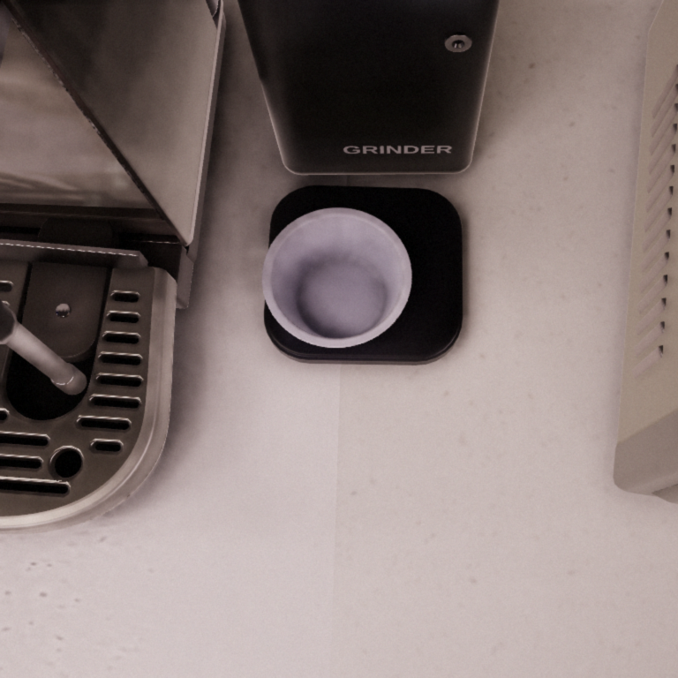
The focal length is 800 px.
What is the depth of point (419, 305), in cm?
45.4
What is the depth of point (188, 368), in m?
0.450
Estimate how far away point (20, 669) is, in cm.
40.2
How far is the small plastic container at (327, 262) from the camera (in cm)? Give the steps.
Real span ≈ 7.7 cm
Opposite edges: (262, 277), (412, 277)
Span in pixels = 412 − 262 = 150 px
Distance = focal length × real span ÷ span in pixels = 800 × 7.7 ÷ 150 = 41.1 cm
